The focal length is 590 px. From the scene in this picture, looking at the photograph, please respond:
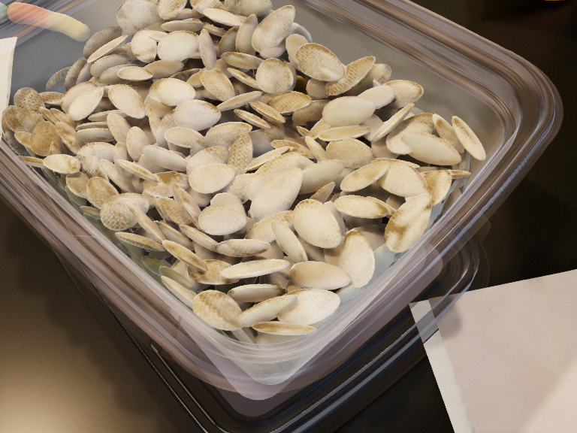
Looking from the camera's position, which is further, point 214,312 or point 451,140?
point 451,140

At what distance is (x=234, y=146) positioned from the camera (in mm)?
199

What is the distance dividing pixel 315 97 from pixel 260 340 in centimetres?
9.5

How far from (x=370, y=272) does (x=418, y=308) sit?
0.057m

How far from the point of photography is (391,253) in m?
0.176

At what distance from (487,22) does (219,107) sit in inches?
6.85

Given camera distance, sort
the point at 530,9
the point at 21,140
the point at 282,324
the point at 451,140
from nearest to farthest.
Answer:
the point at 282,324 → the point at 451,140 → the point at 21,140 → the point at 530,9

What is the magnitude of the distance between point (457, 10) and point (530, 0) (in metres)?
0.040

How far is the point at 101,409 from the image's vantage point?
0.195 m

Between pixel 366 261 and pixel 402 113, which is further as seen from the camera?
pixel 402 113

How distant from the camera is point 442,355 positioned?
0.658 feet

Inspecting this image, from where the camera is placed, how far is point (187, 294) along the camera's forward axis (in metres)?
0.162

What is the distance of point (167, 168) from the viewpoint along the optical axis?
0.204 meters

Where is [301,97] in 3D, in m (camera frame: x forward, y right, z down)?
(0.211, 0.005, -0.042)

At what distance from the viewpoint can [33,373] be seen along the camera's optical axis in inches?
8.02

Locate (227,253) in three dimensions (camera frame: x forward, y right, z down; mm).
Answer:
(173, -18, 11)

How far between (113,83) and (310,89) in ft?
0.260

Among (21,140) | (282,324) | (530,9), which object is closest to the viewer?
(282,324)

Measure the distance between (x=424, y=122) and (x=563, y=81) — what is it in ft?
0.406

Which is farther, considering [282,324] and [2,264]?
[2,264]

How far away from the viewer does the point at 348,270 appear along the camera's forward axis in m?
0.167

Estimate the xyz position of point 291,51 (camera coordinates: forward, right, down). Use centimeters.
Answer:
(21.8, 0.1, -6.1)

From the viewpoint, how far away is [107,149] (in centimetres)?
20.8
